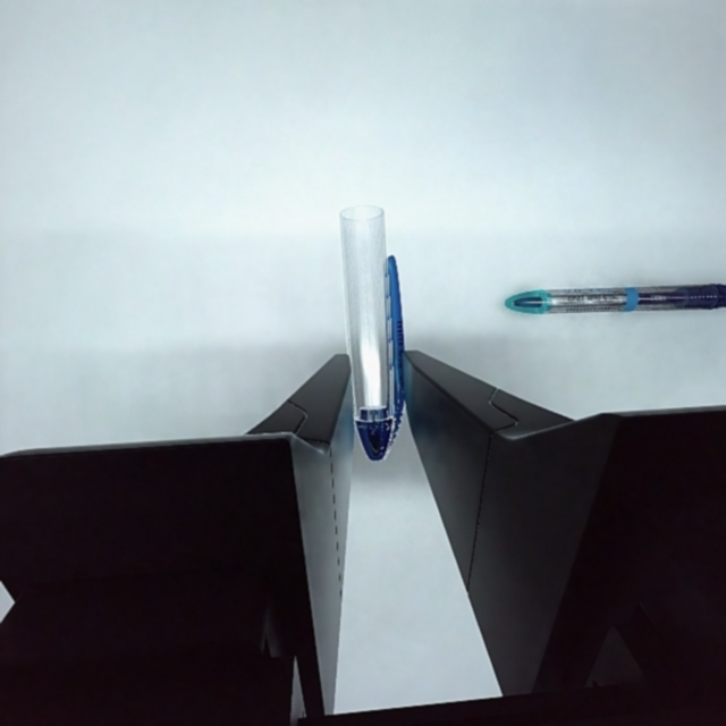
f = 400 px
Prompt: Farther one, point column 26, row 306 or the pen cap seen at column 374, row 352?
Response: Point column 26, row 306.

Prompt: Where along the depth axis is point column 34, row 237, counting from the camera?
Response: Around 0.16 m.

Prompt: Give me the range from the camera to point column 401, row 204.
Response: Around 0.16 m.

